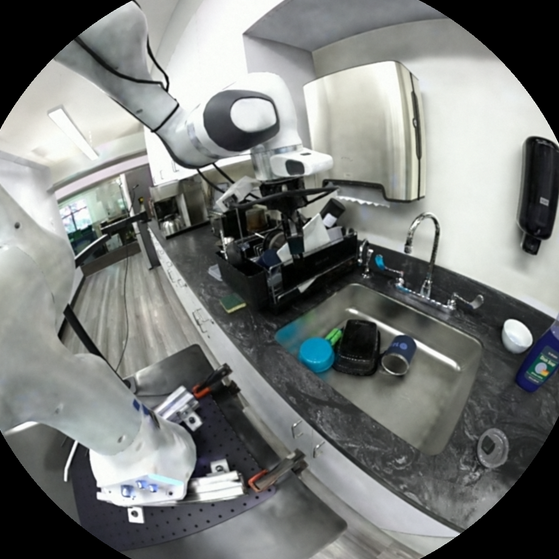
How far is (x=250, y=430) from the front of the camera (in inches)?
14.07

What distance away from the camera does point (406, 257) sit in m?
0.68

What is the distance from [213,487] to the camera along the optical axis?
0.22 metres

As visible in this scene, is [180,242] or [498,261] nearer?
[498,261]

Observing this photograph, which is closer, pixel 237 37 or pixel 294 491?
pixel 294 491

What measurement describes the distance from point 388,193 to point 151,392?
2.598ft

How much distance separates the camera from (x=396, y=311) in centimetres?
67.4

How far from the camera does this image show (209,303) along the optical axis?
75.1 cm

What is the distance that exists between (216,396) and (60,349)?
39.6 centimetres

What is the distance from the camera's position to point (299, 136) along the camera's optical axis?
0.67 m

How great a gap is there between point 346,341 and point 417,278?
34.9cm

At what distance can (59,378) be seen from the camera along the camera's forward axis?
0.09m

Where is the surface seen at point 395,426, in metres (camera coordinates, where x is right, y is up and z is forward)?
(0.301, -0.379, 0.415)

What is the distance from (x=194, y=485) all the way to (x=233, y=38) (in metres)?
1.20

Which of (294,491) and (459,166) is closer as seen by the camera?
(294,491)

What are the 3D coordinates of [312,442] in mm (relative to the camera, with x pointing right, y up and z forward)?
(90, -436, 463)

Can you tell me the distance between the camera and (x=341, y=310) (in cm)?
82.2
